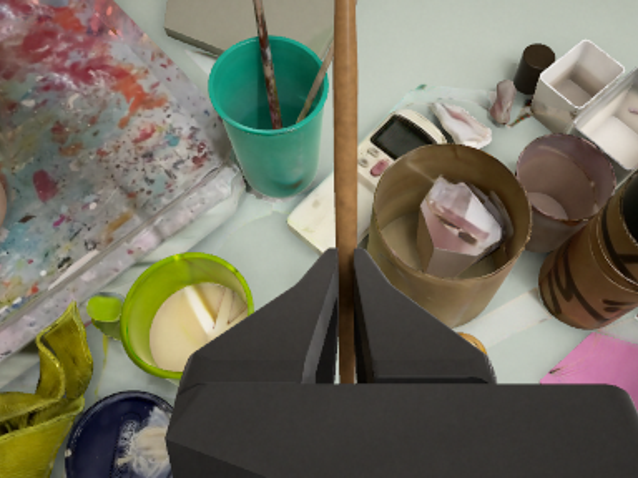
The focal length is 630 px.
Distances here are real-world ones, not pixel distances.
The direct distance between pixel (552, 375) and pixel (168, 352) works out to 293 mm.
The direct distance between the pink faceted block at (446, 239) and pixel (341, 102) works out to 338 mm.
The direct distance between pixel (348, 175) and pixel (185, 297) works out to 341 mm.
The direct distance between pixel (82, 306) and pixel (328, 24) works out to 347 mm.
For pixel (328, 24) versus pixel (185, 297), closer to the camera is pixel (185, 297).
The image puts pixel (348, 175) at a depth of 164 mm.
